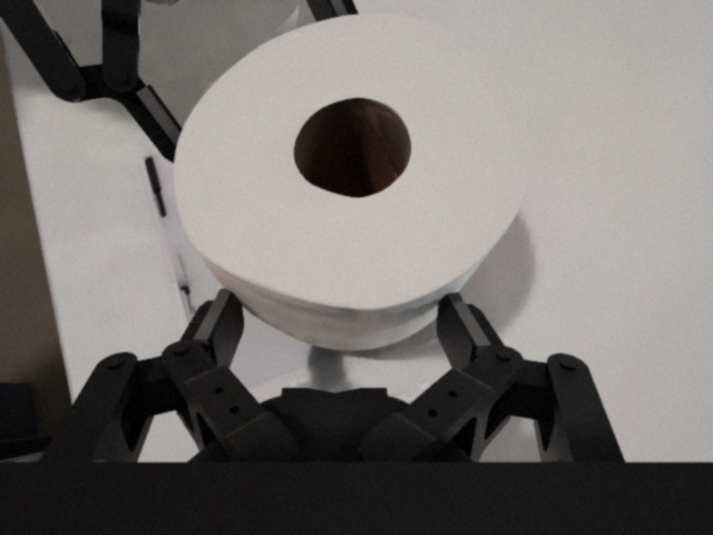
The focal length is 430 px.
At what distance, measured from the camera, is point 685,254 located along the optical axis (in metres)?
0.293

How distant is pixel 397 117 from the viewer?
0.170 meters

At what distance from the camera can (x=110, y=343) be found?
270 mm

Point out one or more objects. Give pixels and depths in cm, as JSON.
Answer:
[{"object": "white toilet paper roll", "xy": [359, 167], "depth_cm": 21.8}]

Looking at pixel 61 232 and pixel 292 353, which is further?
pixel 61 232

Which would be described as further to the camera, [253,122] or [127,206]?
[127,206]

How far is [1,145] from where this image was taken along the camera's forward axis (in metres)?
1.137

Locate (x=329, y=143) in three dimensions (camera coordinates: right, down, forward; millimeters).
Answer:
(-12, -56, 193)

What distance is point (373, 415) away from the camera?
11.7cm

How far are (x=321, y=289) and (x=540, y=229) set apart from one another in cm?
20.8

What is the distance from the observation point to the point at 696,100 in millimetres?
328

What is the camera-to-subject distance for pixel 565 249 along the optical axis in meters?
0.292

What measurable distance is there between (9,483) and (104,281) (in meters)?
0.292

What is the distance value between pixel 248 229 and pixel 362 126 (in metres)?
0.071

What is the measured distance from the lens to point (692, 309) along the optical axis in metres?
0.282

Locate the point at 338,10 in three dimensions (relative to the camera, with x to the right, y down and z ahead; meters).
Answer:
(-0.008, -0.117, 0.196)

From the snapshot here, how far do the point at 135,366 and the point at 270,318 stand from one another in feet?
0.190

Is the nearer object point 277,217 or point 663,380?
point 277,217
